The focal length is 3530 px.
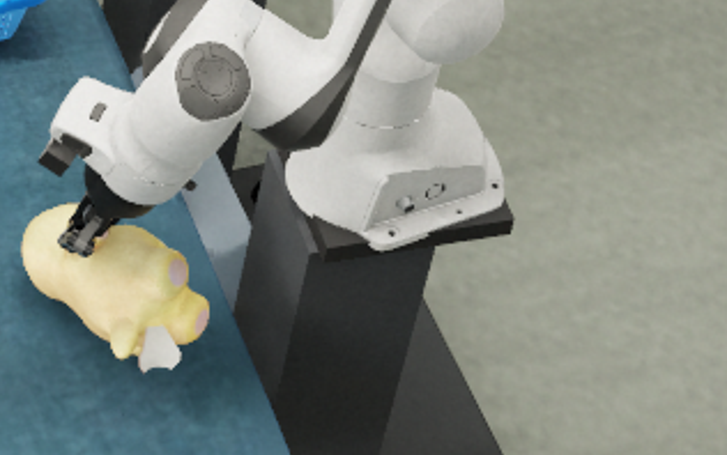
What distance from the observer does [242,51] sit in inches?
121.75

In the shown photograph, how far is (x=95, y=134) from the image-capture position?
10.328ft

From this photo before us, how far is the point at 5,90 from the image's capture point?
11.848ft

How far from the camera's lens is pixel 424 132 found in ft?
11.44

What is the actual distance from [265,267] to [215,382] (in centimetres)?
29.8

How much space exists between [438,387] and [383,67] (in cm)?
98.3

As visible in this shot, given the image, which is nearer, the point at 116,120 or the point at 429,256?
the point at 116,120

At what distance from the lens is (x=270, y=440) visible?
3.37 metres

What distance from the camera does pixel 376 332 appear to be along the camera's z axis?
367.9 cm

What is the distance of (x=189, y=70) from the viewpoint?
304.5 cm

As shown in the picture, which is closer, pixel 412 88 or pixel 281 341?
pixel 412 88

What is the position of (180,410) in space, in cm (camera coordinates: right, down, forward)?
(-17.5, 17.5, 337.7)

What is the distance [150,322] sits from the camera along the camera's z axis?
332.6cm

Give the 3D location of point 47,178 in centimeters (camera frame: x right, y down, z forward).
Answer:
(-31.7, -5.0, 354.3)

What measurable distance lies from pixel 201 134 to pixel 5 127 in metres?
0.56

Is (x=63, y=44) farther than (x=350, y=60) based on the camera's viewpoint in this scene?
Yes

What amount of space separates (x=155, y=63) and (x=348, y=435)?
805 millimetres

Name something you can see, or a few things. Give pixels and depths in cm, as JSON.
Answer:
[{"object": "duck plush", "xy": [150, 311], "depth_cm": 331.6}]
